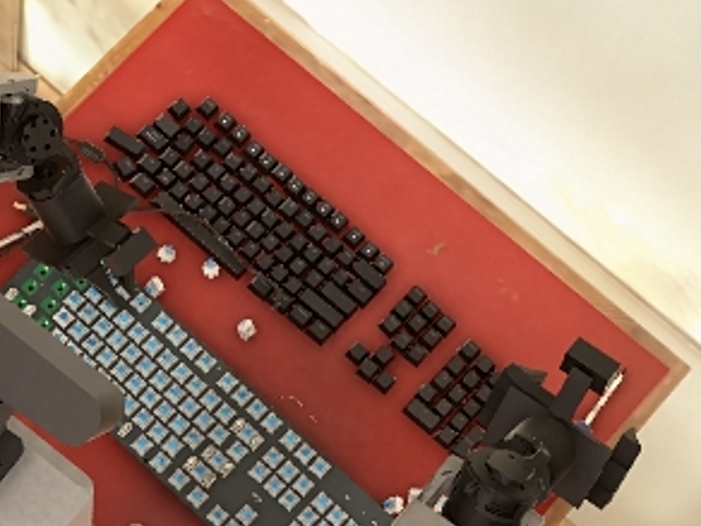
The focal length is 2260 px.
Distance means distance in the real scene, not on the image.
Going straight from the spot at (346,118) to the spot at (378,404) covers 1.0 ft.
The spot at (332,342) is at a depth of 7.2 ft.
Depth comparison of the spot at (346,118) and the spot at (553,421): the farther is the spot at (346,118).
Depth comparison of the spot at (13,486) and the spot at (500,265): the farther is the spot at (500,265).
